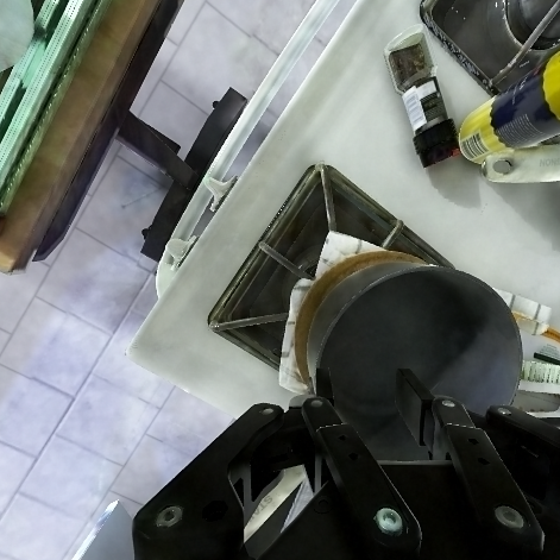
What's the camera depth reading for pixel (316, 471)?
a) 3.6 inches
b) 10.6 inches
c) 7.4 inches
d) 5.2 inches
a
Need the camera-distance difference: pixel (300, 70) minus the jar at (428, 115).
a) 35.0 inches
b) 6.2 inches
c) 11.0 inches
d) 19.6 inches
a
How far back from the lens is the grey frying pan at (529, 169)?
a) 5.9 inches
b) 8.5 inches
b
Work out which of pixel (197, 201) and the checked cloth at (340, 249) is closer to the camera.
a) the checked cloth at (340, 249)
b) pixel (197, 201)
a
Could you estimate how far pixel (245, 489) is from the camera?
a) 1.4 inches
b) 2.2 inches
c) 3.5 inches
c
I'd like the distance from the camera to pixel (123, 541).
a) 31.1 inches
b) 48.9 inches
b
